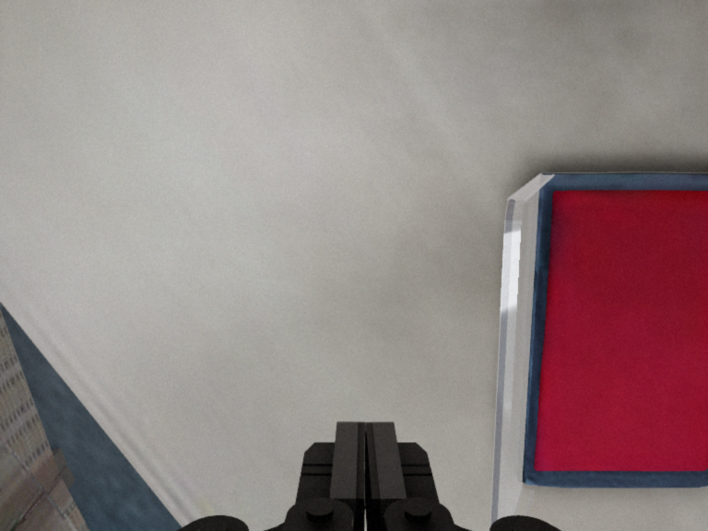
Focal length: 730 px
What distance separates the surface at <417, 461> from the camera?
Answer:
~16.0 cm
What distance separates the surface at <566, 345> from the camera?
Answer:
~27.8 cm
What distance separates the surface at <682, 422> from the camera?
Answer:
~28.6 cm
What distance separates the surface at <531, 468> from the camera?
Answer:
~29.1 cm
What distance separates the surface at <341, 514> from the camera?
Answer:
~13.0 cm
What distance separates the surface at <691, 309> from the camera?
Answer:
~27.5 cm
